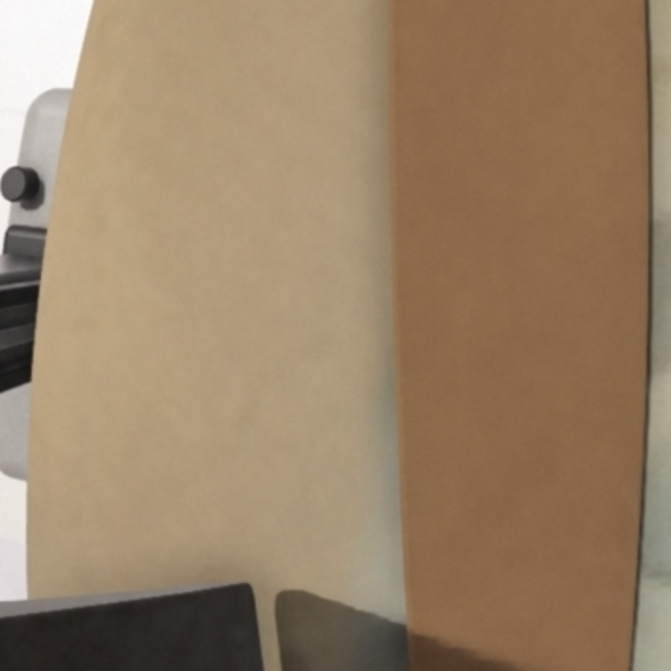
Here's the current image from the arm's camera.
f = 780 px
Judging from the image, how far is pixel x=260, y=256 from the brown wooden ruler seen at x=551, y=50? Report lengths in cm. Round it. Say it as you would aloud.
Three centimetres.
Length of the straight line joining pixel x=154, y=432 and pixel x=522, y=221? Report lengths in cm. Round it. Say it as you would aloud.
Four centimetres.
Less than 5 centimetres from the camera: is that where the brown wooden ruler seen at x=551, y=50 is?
No.
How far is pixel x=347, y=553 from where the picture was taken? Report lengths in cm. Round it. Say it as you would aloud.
Eight centimetres.
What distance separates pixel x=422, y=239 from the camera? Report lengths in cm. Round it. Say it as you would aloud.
Seven centimetres.
